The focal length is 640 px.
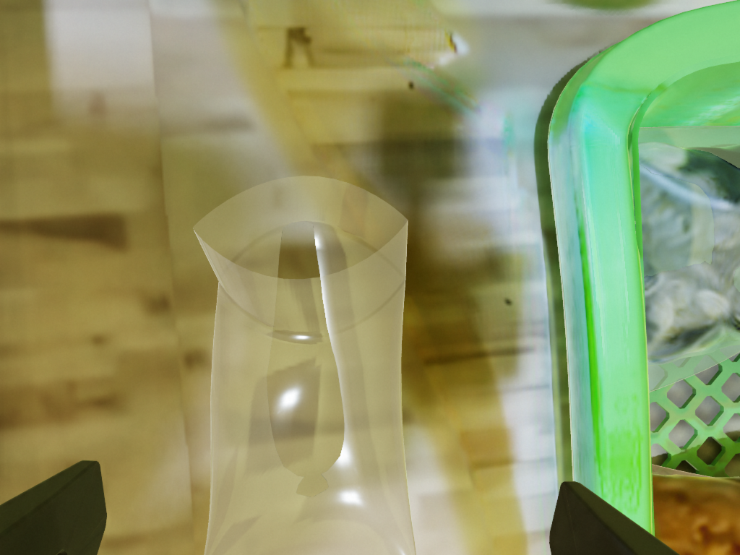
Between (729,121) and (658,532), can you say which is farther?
(729,121)

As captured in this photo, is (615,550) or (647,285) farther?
(647,285)

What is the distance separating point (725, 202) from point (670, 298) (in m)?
0.053

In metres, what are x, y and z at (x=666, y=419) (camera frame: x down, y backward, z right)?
(0.079, -0.357, 0.166)

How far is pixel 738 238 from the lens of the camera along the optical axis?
1.046ft

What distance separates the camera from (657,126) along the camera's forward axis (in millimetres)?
342

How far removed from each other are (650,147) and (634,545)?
0.887 ft

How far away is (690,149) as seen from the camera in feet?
1.031

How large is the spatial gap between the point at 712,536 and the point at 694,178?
0.173 meters

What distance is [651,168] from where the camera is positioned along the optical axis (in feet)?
1.044

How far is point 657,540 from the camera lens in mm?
88

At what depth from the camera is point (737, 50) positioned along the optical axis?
10.45 inches

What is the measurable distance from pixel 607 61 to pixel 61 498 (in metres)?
0.271

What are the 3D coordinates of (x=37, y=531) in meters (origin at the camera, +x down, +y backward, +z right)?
(0.035, -0.088, -0.046)

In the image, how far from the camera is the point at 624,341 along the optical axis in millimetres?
280

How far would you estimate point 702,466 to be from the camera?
360 mm

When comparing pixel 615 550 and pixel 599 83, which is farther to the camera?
pixel 599 83
